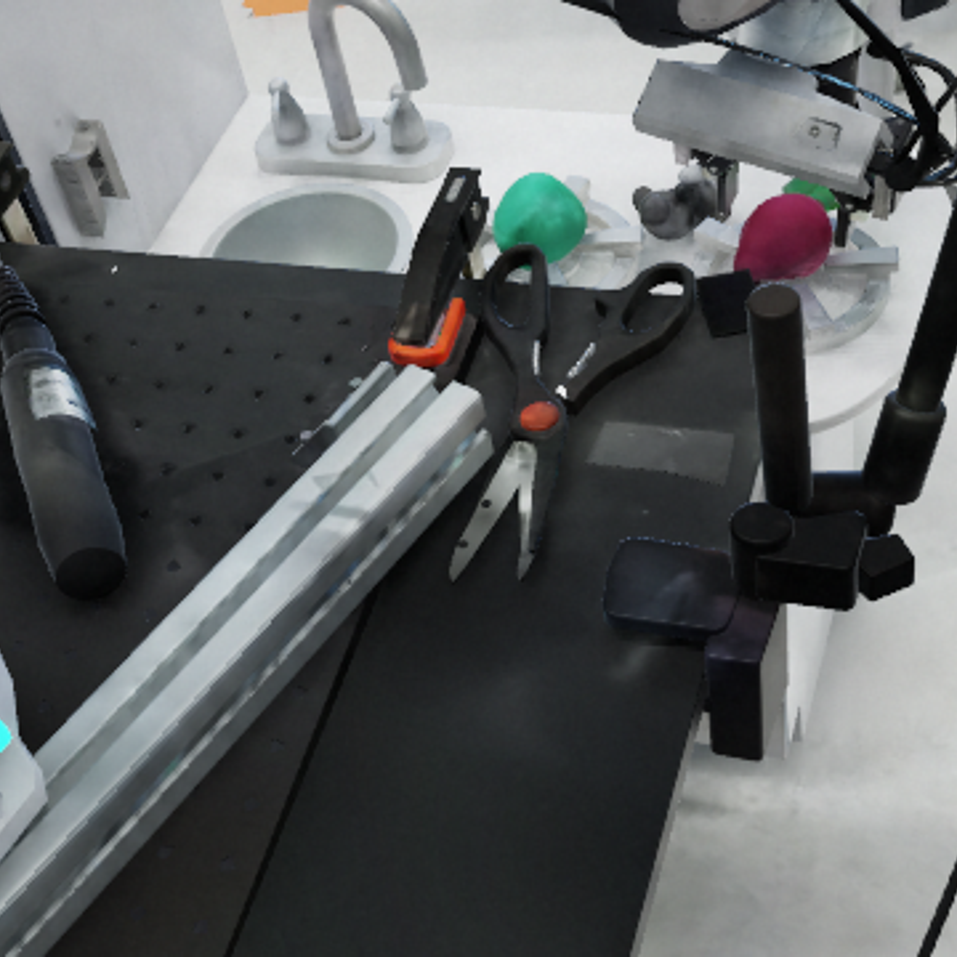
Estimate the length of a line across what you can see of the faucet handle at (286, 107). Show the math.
Physical size ≈ 5.4 cm
Opposite edges: (281, 77), (294, 145)
Size in pixels = √((294 − 281)² + (145 − 77)²) = 69 px
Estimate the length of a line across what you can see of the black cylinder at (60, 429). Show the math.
Physical size ≈ 3.8 cm
Opposite edges: (13, 441), (92, 422)
Size in pixels = √((92 − 13)² + (441 − 422)²) = 81 px
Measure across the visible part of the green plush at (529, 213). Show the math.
Physical size ≈ 6.2 cm
Opposite edges: (497, 206), (586, 226)
Size in pixels = √((586 − 497)² + (226 − 206)²) = 91 px
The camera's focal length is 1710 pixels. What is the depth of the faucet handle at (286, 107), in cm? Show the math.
Depth = focal length × physical size / size in pixels = 1710 × 5.4 / 69 = 133.8 cm
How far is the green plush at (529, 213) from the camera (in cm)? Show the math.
Depth = focal length × physical size / size in pixels = 1710 × 6.2 / 91 = 116.5 cm
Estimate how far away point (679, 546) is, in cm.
66.9
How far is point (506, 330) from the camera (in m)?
0.777
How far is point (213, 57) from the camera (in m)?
1.361
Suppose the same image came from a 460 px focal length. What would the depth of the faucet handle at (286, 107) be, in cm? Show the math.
Depth = focal length × physical size / size in pixels = 460 × 5.4 / 69 = 36.0 cm
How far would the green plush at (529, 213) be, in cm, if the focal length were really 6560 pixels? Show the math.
Depth = focal length × physical size / size in pixels = 6560 × 6.2 / 91 = 446.9 cm
